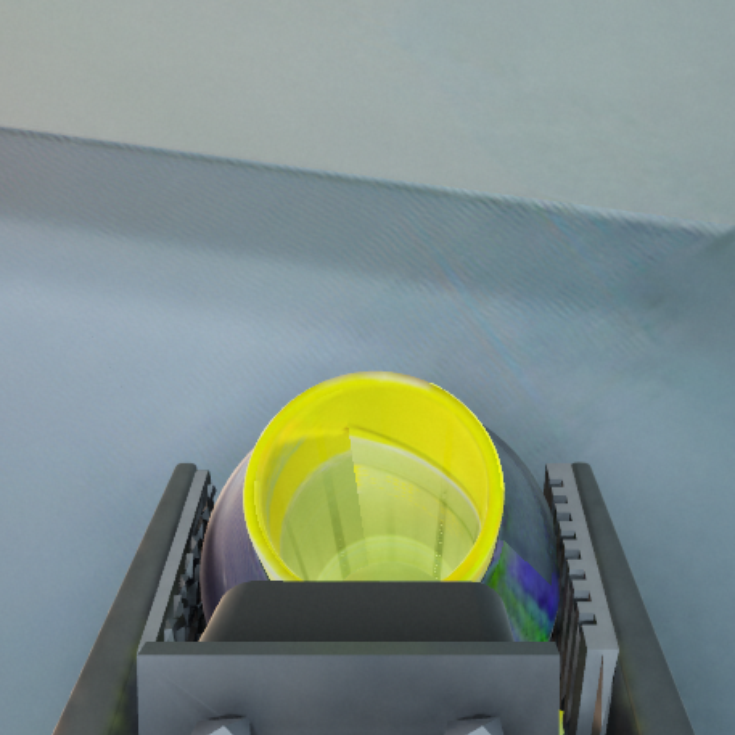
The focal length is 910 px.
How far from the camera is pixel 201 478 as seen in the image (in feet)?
0.486

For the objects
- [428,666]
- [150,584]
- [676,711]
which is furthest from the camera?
[150,584]

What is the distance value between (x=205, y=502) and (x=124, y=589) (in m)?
0.023

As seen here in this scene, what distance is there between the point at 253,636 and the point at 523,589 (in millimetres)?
68

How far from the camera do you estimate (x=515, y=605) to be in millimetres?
125

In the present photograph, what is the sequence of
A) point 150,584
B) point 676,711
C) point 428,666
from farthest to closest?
point 150,584
point 676,711
point 428,666

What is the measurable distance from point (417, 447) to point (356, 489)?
21 millimetres

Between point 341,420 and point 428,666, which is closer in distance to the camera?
point 428,666

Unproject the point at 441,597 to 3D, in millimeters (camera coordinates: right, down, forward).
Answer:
(6, 18, 73)

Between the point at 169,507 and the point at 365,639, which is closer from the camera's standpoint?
the point at 365,639

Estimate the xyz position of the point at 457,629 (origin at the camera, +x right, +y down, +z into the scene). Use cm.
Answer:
(0.7, 1.9, 6.7)

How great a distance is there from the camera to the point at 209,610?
0.135 meters

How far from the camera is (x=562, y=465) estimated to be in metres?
0.147

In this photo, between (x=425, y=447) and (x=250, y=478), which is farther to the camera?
(x=425, y=447)

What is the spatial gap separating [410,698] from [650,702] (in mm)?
61

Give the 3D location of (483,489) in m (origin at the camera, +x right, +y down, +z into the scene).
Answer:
(0.015, 0.016, 0.121)

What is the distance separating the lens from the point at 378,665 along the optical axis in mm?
59

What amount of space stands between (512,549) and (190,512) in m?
0.050

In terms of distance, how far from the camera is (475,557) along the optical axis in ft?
0.360

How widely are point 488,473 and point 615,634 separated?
0.087 feet

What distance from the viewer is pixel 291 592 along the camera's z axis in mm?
74

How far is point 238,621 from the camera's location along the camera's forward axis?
69mm

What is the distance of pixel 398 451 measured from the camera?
14.1 centimetres
